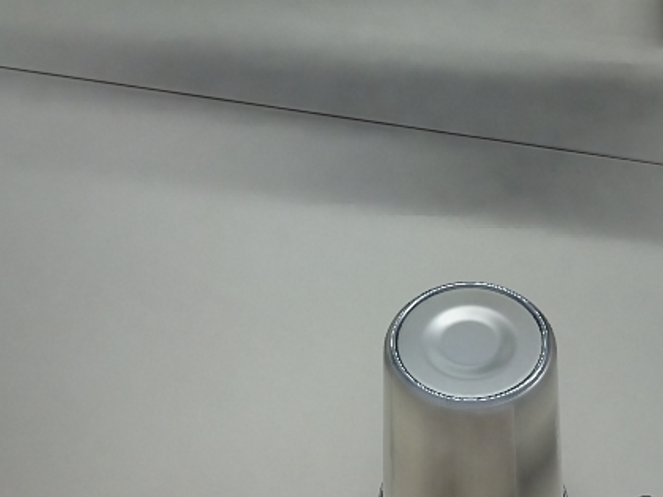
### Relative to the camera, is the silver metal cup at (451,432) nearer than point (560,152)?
yes

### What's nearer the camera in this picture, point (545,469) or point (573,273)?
point (545,469)

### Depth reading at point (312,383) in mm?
436

